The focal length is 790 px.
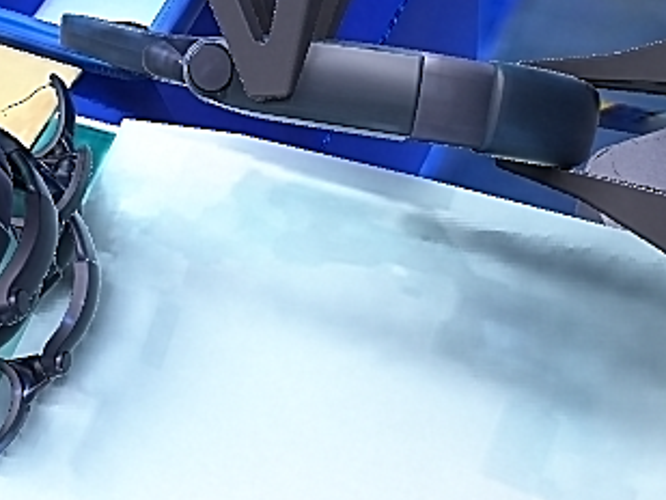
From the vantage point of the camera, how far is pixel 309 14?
222 mm

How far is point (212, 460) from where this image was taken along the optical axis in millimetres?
448

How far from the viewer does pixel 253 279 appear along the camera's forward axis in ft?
1.64

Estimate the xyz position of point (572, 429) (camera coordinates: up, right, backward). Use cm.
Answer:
(-9.9, 13.1, -42.5)

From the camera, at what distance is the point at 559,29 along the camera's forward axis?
1519 mm

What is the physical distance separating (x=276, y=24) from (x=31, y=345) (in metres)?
0.35

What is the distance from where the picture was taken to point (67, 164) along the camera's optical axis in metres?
0.53

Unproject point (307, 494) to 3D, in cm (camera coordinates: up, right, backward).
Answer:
(-13.7, -1.4, -43.0)

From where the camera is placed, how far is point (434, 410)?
442 millimetres

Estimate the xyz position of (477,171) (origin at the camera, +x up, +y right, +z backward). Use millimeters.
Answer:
(134, 252, -1400)

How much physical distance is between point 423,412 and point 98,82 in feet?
1.32

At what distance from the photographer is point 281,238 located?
1.678 ft

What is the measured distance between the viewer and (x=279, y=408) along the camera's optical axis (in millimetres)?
457

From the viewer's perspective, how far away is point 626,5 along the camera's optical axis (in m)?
1.52

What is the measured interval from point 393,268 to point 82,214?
0.696 ft
